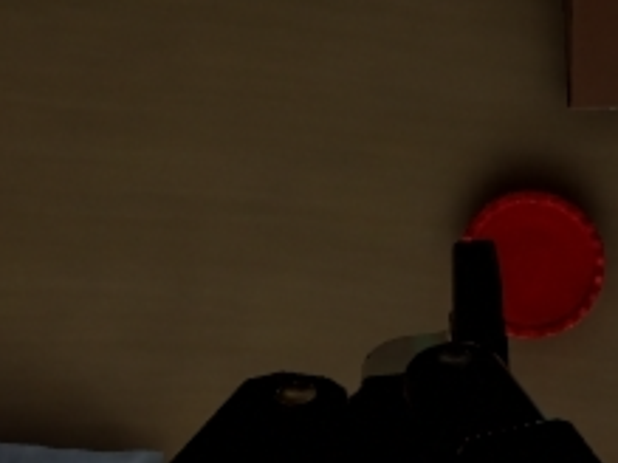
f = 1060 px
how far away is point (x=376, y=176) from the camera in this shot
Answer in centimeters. 24.0 cm.
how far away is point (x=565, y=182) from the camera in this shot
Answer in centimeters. 23.3 cm.
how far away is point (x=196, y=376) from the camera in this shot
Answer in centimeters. 24.9 cm.
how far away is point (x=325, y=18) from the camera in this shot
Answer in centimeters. 23.9 cm.
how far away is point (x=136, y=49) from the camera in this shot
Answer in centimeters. 24.7 cm.
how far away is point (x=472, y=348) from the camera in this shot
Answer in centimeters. 12.7 cm.
